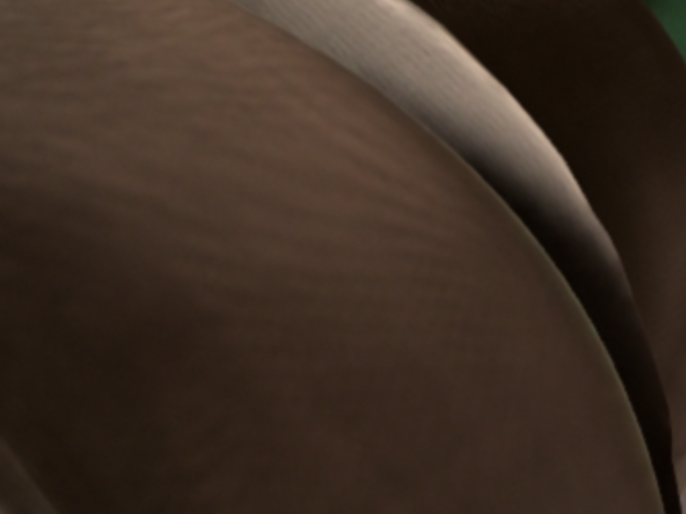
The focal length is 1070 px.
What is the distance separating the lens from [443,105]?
5.09 inches

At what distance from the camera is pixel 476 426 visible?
9.5 centimetres

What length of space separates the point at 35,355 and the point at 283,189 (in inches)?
1.14

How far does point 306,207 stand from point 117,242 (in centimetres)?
1.8

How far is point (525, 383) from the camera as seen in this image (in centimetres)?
10.0

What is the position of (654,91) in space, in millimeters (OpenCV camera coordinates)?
(52, -28, 175)

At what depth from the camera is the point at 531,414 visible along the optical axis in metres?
0.099

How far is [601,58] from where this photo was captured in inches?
6.74

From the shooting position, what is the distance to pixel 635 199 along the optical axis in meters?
0.173

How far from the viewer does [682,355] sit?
18.3 cm

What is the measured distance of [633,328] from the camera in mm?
132

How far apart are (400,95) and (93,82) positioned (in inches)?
1.82

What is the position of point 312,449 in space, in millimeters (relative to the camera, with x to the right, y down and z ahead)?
(-2, 15, 84)

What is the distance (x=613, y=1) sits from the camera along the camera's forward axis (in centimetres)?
17.6

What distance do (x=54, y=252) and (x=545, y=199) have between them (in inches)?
2.61

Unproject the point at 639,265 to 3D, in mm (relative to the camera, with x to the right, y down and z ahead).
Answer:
(50, 1, 175)
